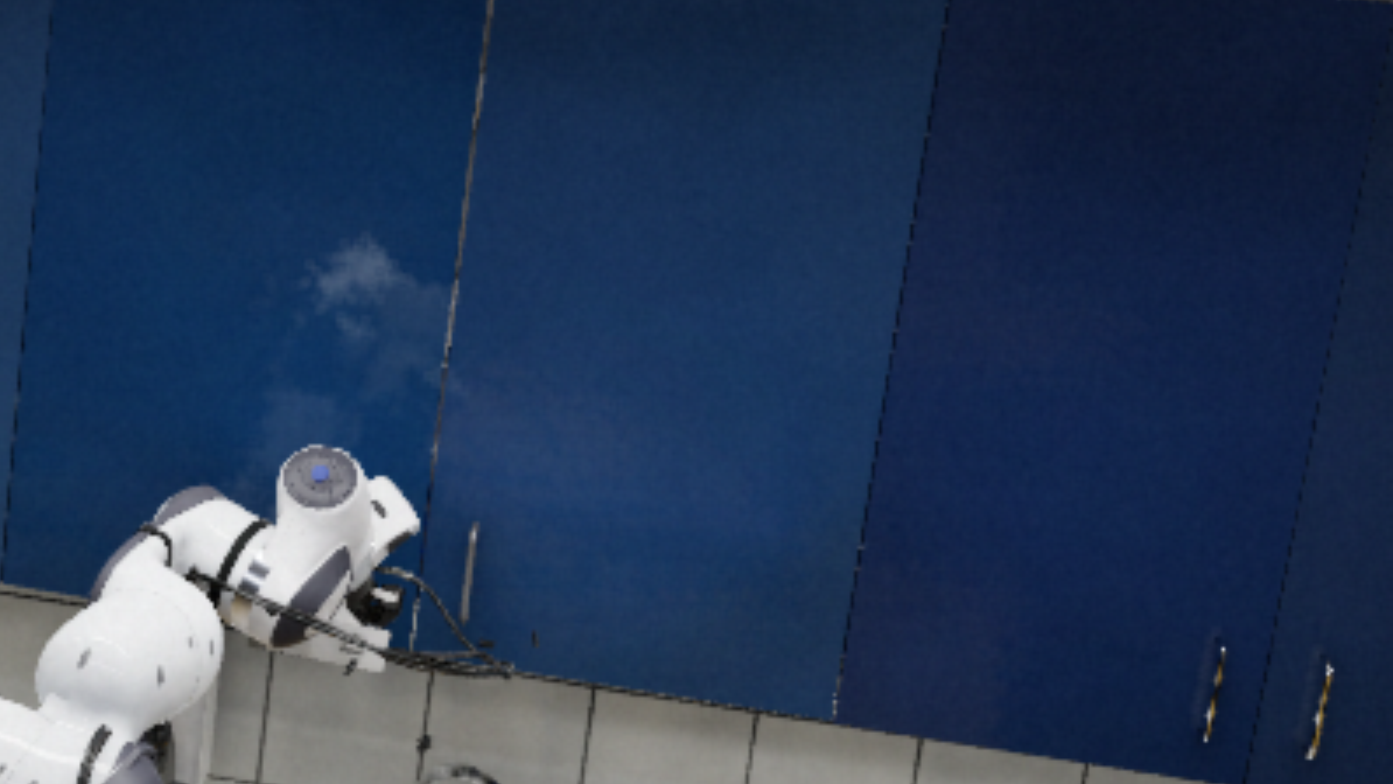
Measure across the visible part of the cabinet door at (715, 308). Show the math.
True size: about 45.5 cm
Edge pixels: (458, 275), (895, 332)
Size in the image = sqrt((895 - 458)^2 + (332 - 275)^2) = 441 px
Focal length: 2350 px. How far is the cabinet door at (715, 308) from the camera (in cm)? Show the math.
Distance from the camera = focal length * true size / size in the image = 2350 * 45.5 / 441 = 242.5 cm
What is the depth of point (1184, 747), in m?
2.460
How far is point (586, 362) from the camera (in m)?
2.460
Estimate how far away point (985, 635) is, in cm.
246.3
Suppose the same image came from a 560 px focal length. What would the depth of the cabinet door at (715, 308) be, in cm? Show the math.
Distance from the camera = focal length * true size / size in the image = 560 * 45.5 / 441 = 57.8 cm
